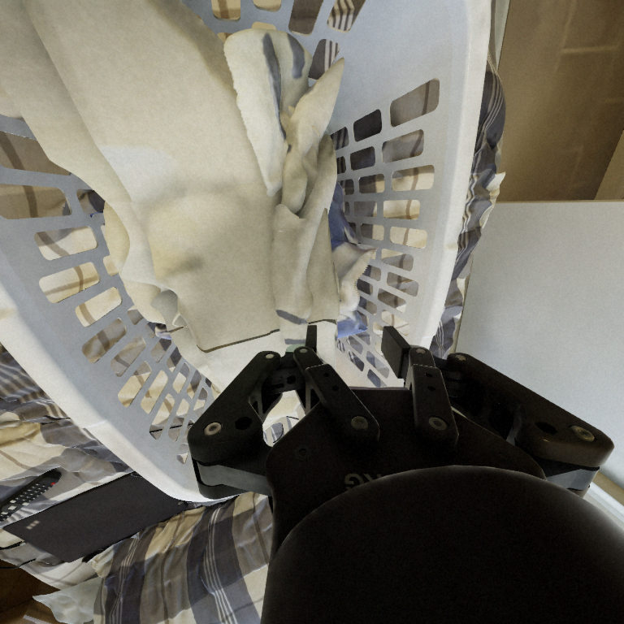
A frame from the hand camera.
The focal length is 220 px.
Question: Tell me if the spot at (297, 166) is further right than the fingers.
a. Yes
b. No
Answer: b. No

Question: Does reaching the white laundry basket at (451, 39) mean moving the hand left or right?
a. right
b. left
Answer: a. right

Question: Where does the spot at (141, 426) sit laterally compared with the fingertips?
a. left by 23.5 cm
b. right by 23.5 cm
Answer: a. left by 23.5 cm

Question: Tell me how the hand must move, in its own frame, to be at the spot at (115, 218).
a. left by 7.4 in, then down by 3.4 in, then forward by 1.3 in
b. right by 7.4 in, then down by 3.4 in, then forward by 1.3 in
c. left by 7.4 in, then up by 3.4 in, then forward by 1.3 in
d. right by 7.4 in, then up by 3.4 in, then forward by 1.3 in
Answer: c. left by 7.4 in, then up by 3.4 in, then forward by 1.3 in

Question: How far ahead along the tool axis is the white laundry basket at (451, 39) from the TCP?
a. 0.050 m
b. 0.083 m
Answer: b. 0.083 m

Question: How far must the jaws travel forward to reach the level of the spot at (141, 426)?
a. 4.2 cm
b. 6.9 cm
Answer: a. 4.2 cm

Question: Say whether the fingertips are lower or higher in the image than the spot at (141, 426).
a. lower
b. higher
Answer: b. higher

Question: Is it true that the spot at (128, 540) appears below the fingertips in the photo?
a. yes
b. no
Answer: a. yes

